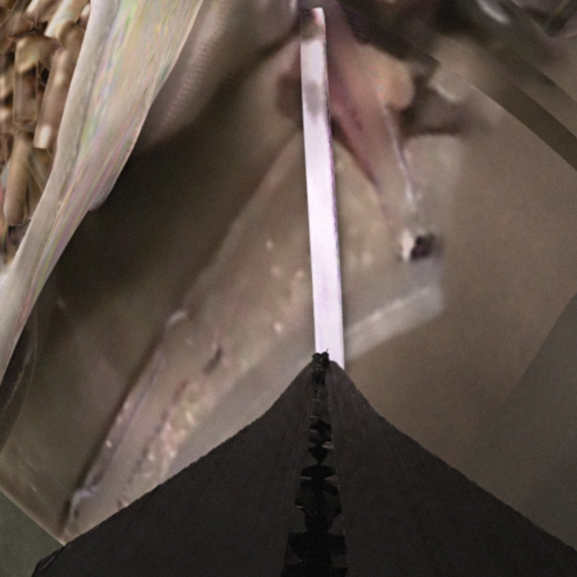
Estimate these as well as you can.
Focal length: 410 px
Input: Find how much deeper the spot at (572, 399) is than the cable @ (575, 1) in this image. No need to be exact. Write numbers in words.
Output: four centimetres
Input: How far off is the spot at (21, 102) from the cable @ (575, 1)? No need to be exact. Write numbers in words.
Output: twenty-one centimetres
Input: Distance of the spot at (311, 255) from the lens? No need to be exact. Write numbers in words.
Output: nineteen centimetres
Input: If I'm looking through this camera, how far away is the spot at (425, 451)? No need to be exact. Write numbers in words.
Output: four centimetres
Input: the spot at (340, 403) further from lens than the spot at (314, 213)
Reply YES or NO.
Output: NO
